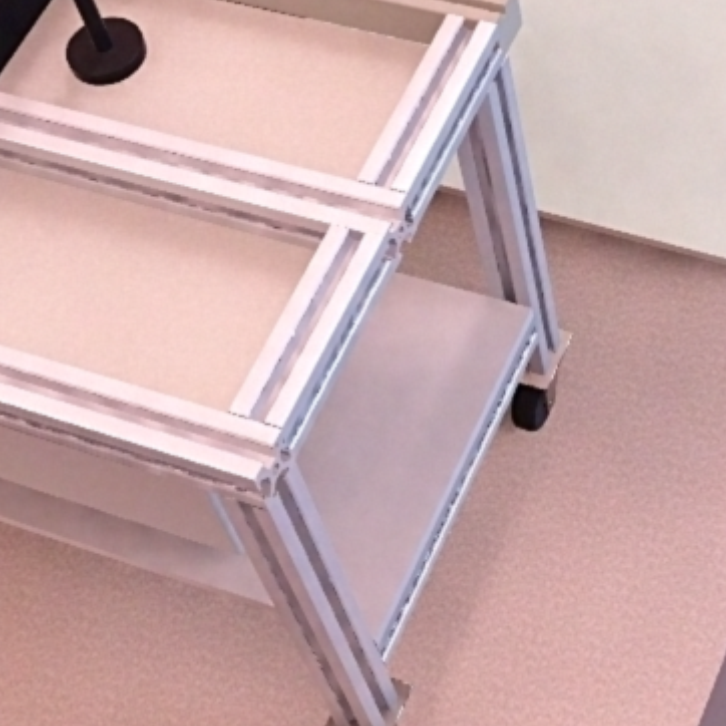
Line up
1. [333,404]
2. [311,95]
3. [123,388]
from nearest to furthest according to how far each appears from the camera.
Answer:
1. [123,388]
2. [311,95]
3. [333,404]

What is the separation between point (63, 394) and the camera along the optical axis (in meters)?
1.234

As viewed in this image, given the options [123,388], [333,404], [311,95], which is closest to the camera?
[123,388]

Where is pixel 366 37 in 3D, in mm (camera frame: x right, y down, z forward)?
(3, -244, 1401)

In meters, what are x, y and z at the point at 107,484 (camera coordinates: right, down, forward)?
(-0.199, 0.095, 1.479)

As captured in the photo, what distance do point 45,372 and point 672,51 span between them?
0.622 metres

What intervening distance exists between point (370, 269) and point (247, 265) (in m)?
0.108

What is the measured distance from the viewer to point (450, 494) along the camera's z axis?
4.928 ft

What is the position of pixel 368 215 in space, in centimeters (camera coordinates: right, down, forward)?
(0.4, -10.0, 126.9)

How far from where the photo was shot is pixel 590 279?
181.0 centimetres

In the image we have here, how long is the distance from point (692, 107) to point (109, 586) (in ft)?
2.231

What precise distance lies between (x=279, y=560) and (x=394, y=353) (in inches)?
14.07

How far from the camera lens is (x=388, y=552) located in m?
1.467

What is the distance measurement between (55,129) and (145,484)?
27.8 centimetres

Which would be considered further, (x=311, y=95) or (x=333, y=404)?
(x=333, y=404)

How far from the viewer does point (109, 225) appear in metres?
1.345

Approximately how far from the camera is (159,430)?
119.1 centimetres

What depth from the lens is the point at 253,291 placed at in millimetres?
1288

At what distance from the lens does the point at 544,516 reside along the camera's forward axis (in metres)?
1.676

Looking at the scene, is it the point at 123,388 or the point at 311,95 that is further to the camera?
the point at 311,95

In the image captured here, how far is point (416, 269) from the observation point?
73.12 inches

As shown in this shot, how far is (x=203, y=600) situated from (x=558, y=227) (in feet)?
1.676
